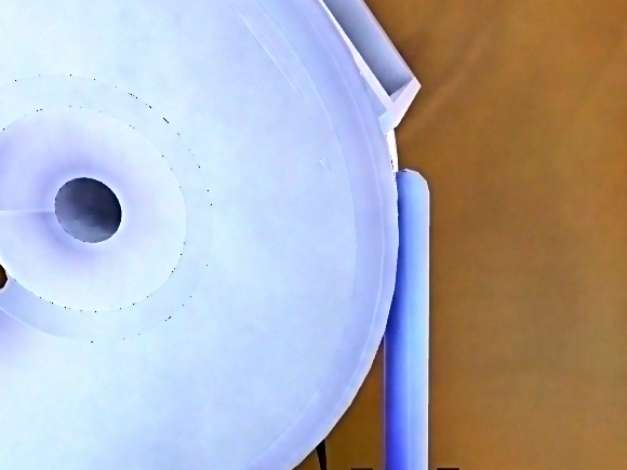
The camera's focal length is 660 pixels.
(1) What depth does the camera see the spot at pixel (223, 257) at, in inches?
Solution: 4.1 in
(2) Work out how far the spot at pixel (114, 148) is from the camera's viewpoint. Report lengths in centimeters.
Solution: 10.5 cm
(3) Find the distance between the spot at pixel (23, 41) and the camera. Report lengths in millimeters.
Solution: 98 mm
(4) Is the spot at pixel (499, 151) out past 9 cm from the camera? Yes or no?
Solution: yes
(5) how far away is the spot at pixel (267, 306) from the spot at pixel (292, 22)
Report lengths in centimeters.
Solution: 4.0 cm
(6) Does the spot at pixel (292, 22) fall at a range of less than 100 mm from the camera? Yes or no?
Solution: yes
